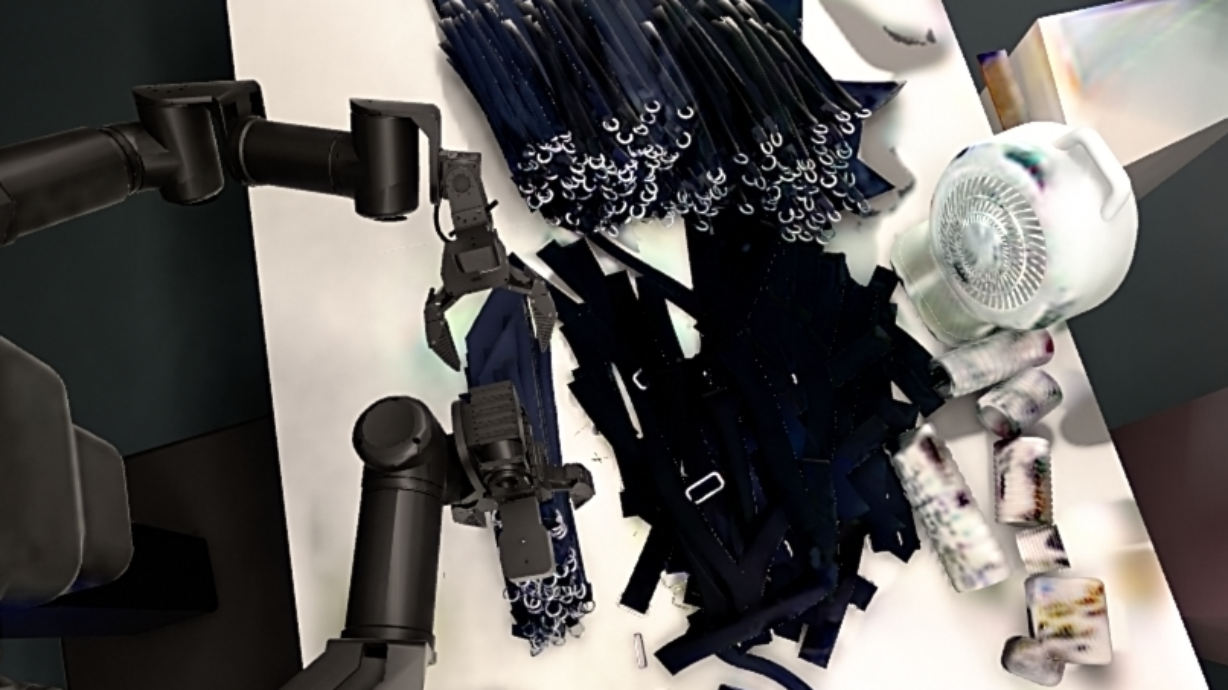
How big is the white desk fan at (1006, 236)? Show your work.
Physical span ≈ 30.2 cm
Opposite edges: (900, 282), (1130, 184)
Apparent span = √((1130 - 900)² + (282 - 184)²) = 250 px
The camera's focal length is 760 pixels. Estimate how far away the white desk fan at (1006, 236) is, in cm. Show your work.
Depth = focal length × physical span / apparent span = 760 × 30.2 / 250 = 91.8 cm
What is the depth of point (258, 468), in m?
1.540
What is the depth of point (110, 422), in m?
1.907
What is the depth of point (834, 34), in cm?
123.8
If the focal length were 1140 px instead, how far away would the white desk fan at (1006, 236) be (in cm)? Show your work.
Depth = focal length × physical span / apparent span = 1140 × 30.2 / 250 = 137.7 cm
